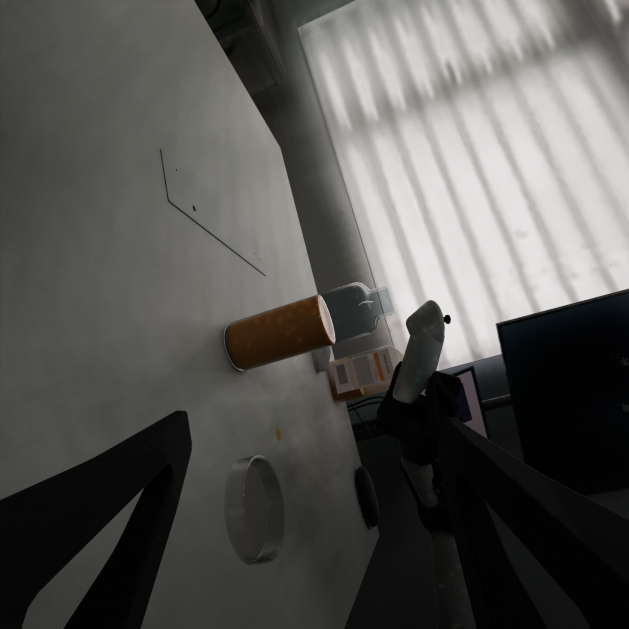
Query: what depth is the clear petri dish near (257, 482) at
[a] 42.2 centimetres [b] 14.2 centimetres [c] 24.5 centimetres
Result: a
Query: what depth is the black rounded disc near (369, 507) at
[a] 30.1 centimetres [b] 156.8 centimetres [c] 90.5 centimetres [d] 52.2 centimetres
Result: c
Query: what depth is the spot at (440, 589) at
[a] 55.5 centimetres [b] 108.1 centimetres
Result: a
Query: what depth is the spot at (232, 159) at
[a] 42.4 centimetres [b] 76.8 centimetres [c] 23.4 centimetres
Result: b
